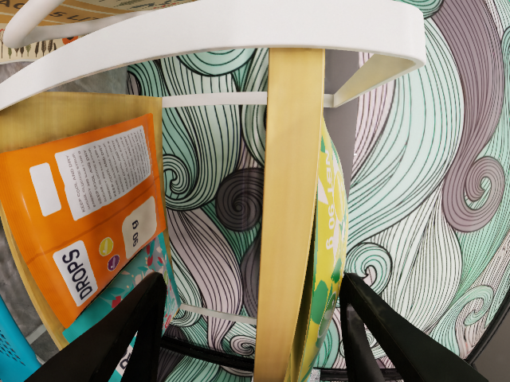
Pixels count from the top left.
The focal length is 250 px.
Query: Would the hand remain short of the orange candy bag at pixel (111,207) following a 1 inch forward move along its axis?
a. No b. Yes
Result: b
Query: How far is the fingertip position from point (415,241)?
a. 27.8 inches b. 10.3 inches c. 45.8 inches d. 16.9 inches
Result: d
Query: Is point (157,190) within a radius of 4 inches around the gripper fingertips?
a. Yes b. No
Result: b
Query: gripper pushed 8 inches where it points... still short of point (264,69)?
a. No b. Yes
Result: b
